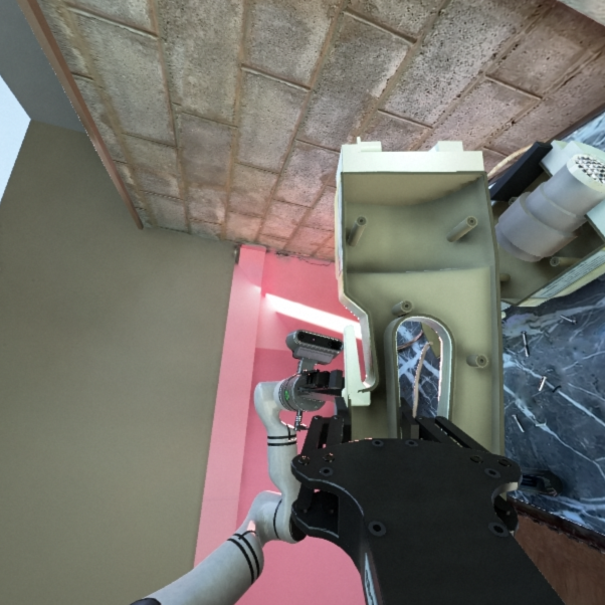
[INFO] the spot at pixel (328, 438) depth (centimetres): 14.4
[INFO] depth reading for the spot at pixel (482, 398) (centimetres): 18.6
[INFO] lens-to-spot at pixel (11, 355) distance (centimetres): 150.5
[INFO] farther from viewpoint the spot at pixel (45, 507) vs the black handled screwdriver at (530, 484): spot at pixel (45, 507)
